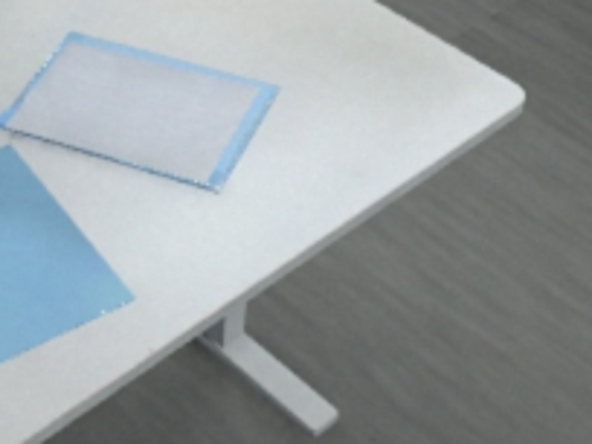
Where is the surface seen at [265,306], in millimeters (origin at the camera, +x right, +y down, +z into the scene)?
(-61, 168, 2574)

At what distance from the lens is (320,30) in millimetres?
1957

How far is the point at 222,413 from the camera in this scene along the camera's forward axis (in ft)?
7.809

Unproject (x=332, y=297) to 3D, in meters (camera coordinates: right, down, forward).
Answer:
(0.070, 0.152, 2.604)

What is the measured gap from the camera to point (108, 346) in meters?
1.505

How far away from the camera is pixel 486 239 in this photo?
9.017 ft

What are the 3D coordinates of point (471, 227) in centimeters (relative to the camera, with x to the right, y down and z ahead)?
(35.7, 1.5, 276.9)

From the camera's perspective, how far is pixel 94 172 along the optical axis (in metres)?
1.713

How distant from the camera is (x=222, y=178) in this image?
5.606ft

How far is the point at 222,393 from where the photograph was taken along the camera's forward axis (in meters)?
2.413

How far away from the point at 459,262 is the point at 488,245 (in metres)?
0.081

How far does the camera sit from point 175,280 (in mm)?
1588

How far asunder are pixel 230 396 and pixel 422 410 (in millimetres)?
353

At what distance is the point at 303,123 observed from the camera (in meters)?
1.809
